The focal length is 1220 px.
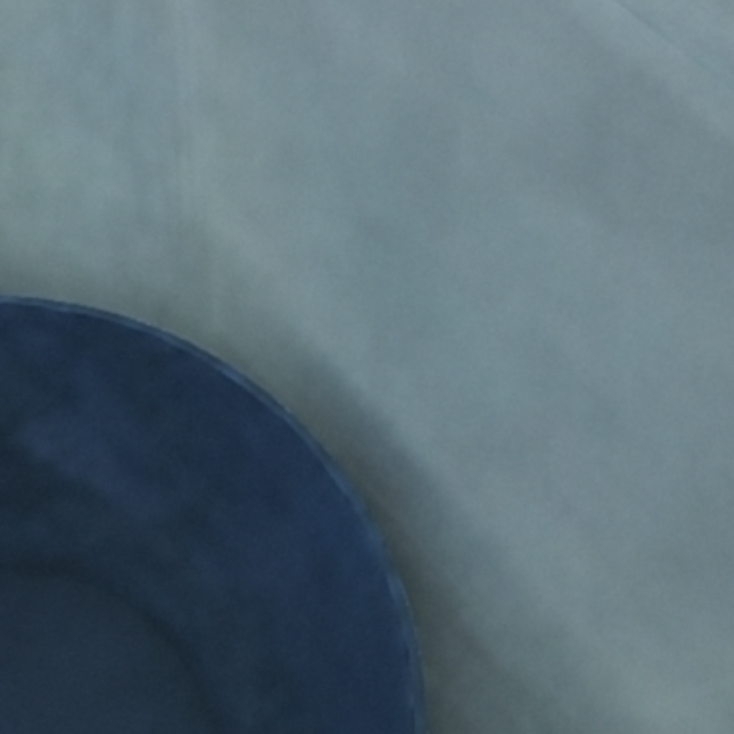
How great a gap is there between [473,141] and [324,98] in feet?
0.119

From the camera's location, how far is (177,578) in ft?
0.896

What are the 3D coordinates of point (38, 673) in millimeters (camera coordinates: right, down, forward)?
(-73, 68, 264)

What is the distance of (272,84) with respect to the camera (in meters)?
0.213

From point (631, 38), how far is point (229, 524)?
154 millimetres

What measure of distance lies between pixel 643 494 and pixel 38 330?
13.1 cm

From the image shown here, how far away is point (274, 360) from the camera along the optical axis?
0.270 m

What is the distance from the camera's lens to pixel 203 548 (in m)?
0.271

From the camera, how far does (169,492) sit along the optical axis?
0.271 m

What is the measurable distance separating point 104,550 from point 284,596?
0.154 ft

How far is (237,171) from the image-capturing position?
0.789 feet

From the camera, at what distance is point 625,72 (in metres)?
0.147

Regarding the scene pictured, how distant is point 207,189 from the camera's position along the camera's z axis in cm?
25.5

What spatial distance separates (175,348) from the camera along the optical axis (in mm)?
242

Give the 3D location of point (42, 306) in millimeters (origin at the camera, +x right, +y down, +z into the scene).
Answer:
(-66, -12, 244)

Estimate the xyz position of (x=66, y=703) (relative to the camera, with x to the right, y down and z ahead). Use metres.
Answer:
(-0.066, 0.074, 0.261)

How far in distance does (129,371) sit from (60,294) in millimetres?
49
